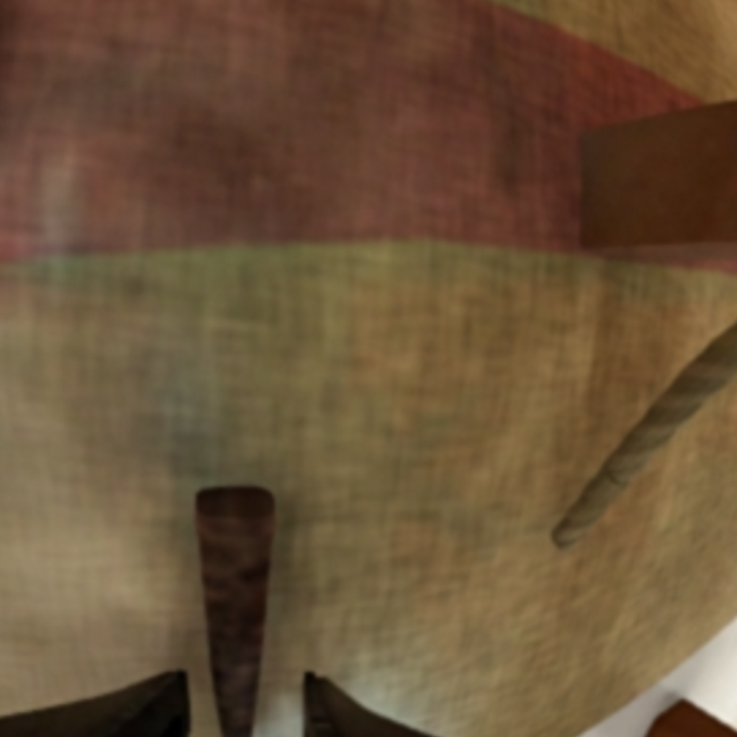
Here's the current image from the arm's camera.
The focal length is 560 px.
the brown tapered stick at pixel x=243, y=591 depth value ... 4.2 inches.
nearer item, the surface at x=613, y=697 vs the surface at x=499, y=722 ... The surface at x=499, y=722.
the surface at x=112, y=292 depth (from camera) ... 3.8 inches.
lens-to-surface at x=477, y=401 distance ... 5.6 inches.
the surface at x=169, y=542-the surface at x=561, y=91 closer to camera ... The surface at x=169, y=542.
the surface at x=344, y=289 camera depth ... 4.7 inches.
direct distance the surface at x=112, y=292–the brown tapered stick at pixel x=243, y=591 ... 2.6 inches.
